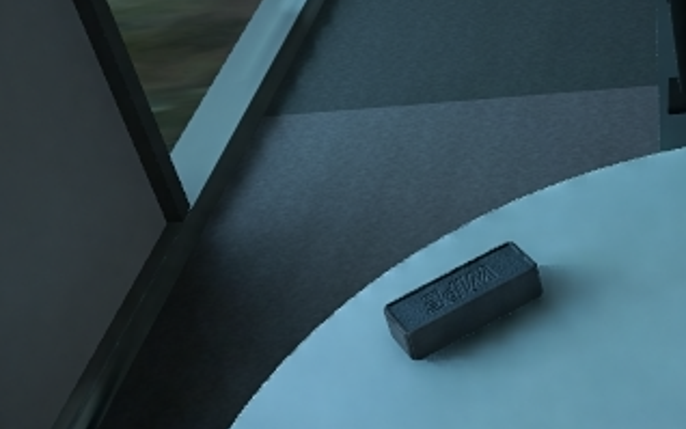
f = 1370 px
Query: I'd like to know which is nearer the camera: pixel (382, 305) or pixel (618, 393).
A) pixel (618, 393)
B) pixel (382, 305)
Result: A
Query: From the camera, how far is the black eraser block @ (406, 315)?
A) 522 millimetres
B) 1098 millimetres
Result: B
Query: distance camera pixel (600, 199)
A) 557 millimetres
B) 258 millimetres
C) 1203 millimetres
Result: C
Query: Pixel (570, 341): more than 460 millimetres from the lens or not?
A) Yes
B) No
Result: A
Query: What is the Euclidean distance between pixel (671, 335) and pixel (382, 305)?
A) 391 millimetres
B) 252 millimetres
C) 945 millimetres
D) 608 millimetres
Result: B
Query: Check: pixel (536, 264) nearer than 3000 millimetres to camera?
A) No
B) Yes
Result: B
